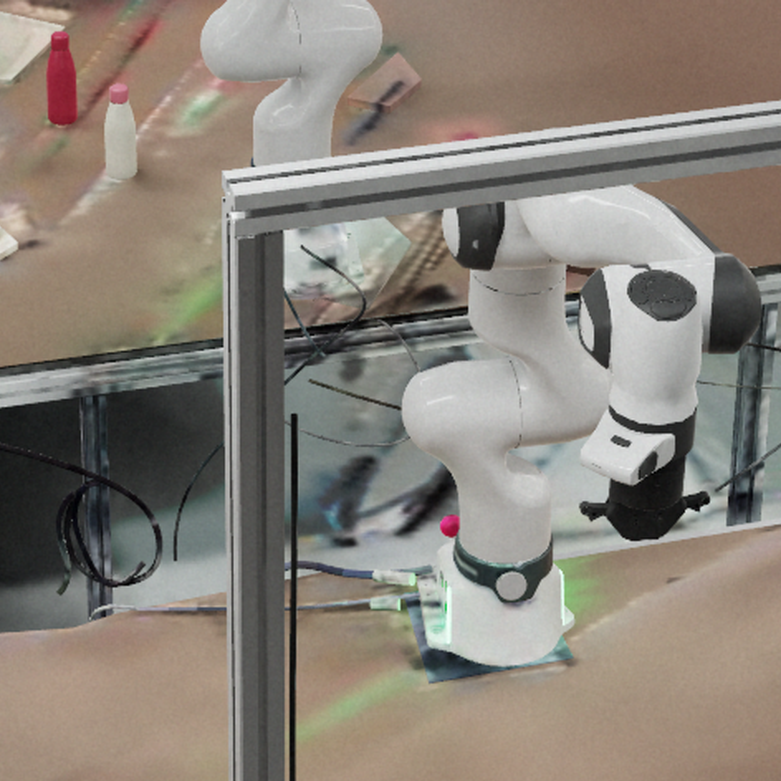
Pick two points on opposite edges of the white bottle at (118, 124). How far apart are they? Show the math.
Physical size ≈ 14.9 cm
Endpoints: (117, 84), (121, 180)
Size in the image = √((121 − 117)² + (180 − 84)²) = 96 px
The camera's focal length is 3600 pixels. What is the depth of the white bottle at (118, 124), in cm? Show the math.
Depth = focal length × physical size / size in the image = 3600 × 14.9 / 96 = 558.8 cm
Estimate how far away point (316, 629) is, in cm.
442.3
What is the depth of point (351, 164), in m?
2.857
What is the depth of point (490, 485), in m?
4.239
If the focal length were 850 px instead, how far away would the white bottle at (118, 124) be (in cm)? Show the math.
Depth = focal length × physical size / size in the image = 850 × 14.9 / 96 = 131.9 cm
